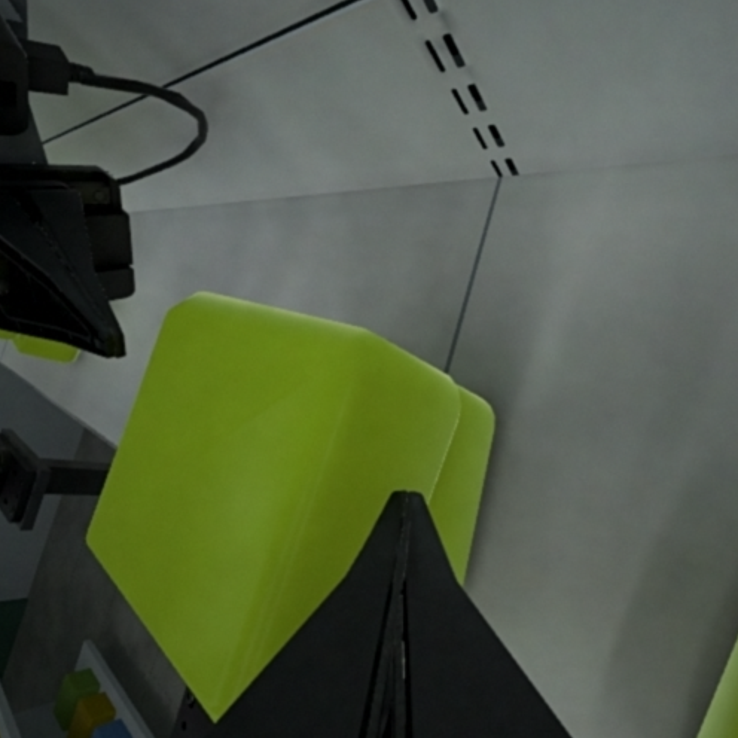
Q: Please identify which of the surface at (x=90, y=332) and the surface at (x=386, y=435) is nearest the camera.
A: The surface at (x=386, y=435).
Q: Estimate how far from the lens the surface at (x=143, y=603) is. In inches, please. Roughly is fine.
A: 5in.
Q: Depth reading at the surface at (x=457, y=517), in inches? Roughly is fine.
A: 7in.
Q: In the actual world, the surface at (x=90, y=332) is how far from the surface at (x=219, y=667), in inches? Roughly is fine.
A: 6in.
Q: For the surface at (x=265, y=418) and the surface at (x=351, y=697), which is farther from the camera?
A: The surface at (x=265, y=418).
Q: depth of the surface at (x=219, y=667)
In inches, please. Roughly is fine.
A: 4in.
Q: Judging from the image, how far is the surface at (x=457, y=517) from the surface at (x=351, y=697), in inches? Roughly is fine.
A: 6in.
